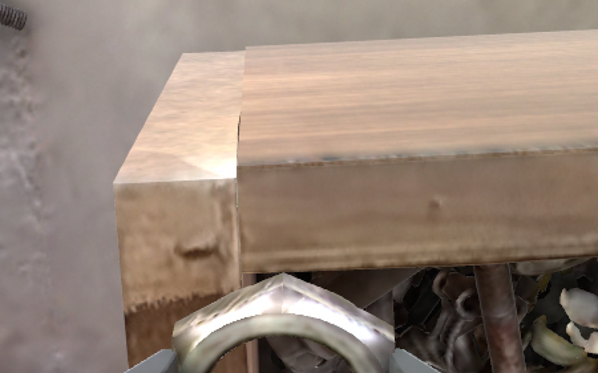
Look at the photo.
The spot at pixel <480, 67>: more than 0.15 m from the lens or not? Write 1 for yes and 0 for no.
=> 1
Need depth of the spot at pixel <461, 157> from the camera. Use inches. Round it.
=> 8
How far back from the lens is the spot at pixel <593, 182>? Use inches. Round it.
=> 8
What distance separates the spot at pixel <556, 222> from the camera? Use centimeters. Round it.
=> 21
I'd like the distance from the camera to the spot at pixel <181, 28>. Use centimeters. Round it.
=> 39
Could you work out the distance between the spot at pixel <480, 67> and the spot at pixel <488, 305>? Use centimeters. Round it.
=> 7
